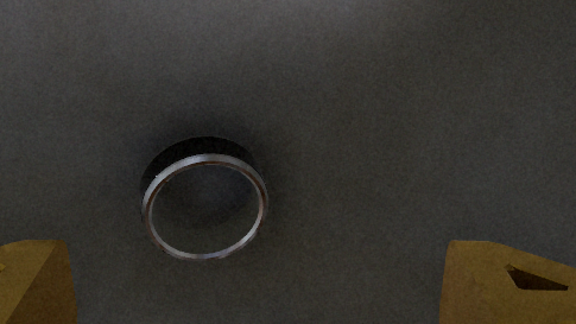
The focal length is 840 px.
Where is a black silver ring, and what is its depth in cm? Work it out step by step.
Location: (179, 243)
Edges: (139, 198), (268, 198)
Size in the image = 268 − 139 = 129 px
Real size ≈ 2.1 cm
Depth = focal length × real size / size in the image = 840 × 2.1 / 129 = 13.7 cm
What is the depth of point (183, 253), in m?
0.14
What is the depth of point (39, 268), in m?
0.08
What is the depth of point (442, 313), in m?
0.10
